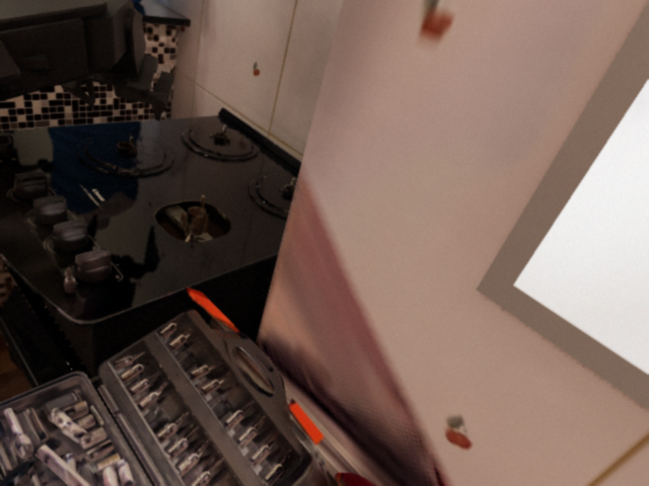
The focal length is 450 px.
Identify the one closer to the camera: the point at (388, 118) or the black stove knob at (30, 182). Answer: the point at (388, 118)
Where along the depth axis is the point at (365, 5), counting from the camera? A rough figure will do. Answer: roughly 34 cm
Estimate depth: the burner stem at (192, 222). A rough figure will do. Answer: roughly 71 cm
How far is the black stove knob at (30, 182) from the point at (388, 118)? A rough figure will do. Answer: roughly 56 cm
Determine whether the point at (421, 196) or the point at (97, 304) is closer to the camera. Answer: the point at (421, 196)
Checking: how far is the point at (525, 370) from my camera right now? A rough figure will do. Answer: roughly 33 cm
